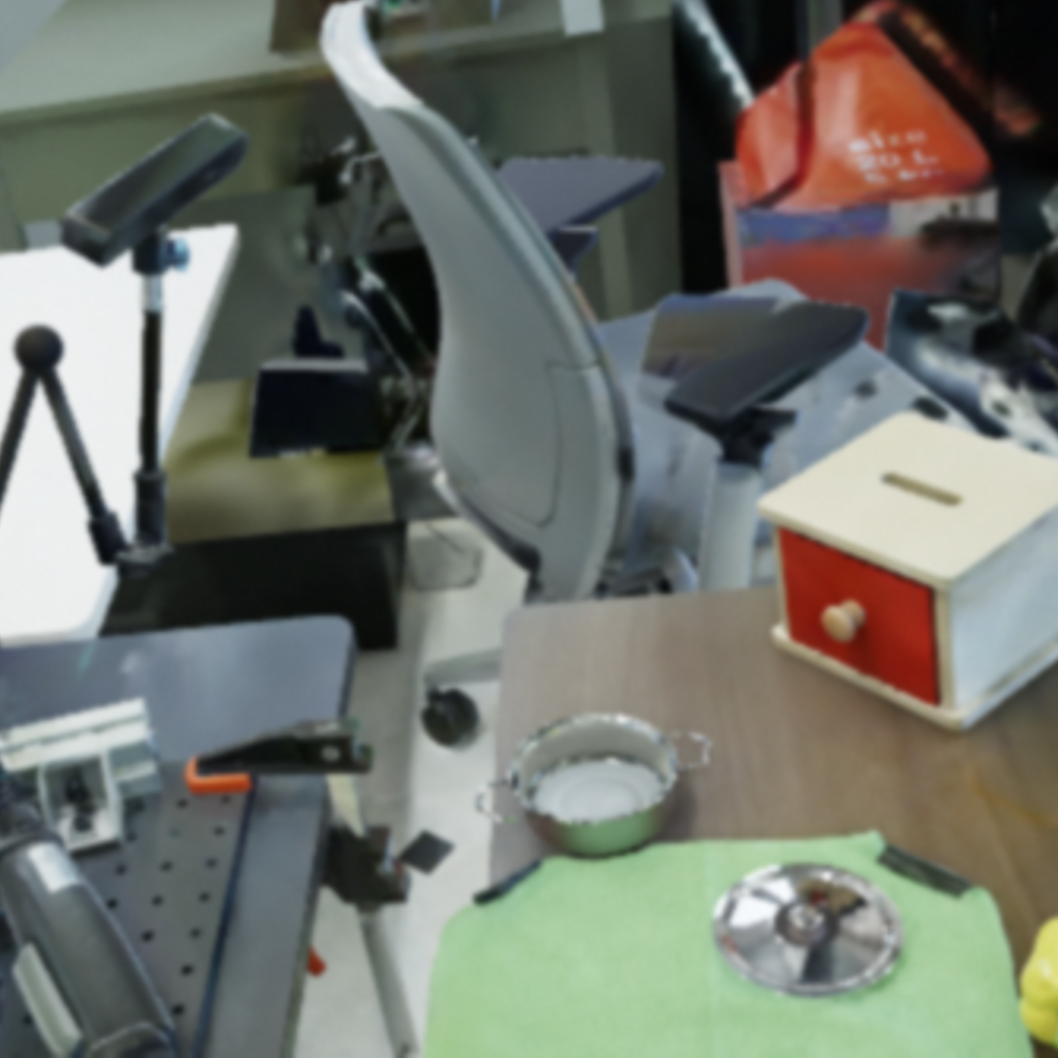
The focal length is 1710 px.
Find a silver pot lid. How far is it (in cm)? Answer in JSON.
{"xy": [775, 936], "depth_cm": 90.4}
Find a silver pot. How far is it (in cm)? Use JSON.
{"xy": [560, 794], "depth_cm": 104.7}
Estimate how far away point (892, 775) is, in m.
1.01
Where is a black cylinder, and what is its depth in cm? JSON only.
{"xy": [74, 977], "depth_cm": 79.8}
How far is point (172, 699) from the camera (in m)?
1.08
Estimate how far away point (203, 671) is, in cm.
110.3
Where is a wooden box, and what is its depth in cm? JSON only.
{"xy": [904, 519], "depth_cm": 105.0}
